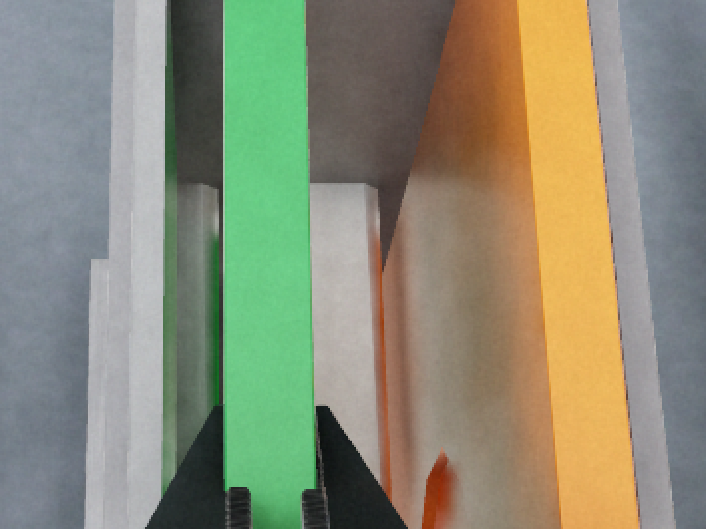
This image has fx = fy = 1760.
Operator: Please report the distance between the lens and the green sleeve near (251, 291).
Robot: Roughly 159 millimetres
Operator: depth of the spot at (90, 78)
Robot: Roughly 418 millimetres
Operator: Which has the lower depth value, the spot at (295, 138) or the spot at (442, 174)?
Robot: The spot at (295, 138)
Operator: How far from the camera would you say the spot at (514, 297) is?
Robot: Roughly 205 millimetres
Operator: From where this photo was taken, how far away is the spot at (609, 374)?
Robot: Roughly 186 millimetres
